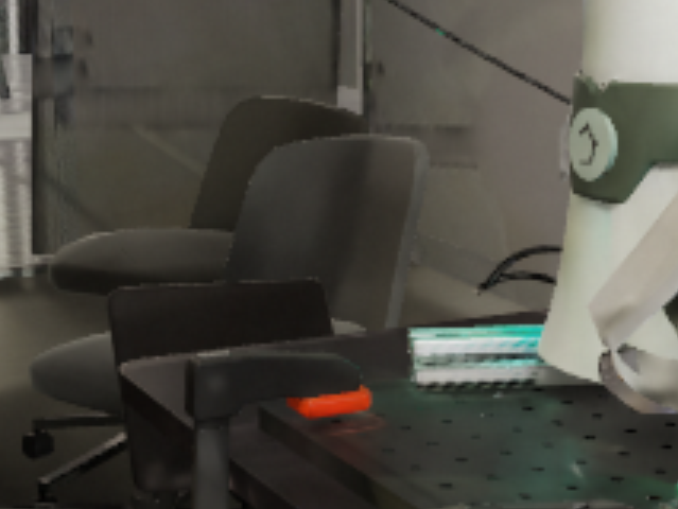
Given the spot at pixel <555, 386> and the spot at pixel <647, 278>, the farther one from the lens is the spot at pixel <555, 386>.
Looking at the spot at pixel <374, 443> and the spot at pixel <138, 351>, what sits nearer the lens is the spot at pixel <374, 443>.
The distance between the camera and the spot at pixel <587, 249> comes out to 722 millimeters.
